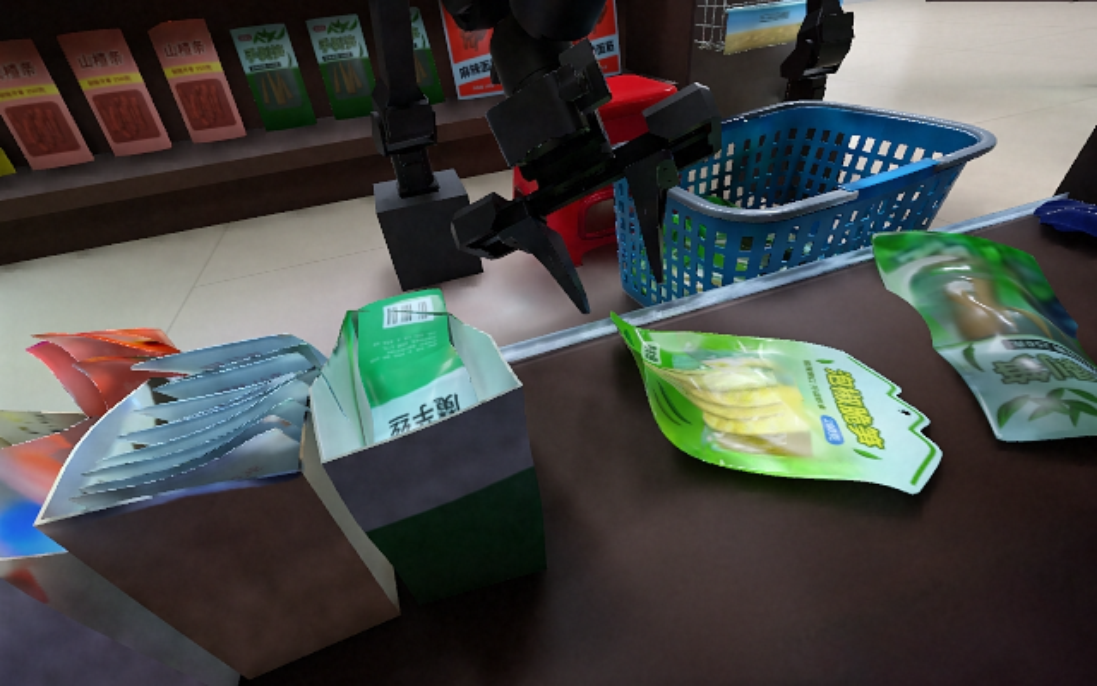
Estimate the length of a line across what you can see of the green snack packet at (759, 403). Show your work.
Physical span ≈ 17.2 cm
Edge pixels: (644, 386), (922, 429)
Span in the image = sqrt((922 - 644)^2 + (429 - 386)^2) = 281 px
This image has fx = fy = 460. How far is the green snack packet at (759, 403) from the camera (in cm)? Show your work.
Depth = focal length * physical span / span in the image = 460 * 17.2 / 281 = 28.2 cm
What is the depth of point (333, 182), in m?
1.131
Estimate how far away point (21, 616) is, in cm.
14.7
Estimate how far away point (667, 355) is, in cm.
36.6
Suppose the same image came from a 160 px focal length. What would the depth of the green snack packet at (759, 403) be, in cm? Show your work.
Depth = focal length * physical span / span in the image = 160 * 17.2 / 281 = 9.8 cm
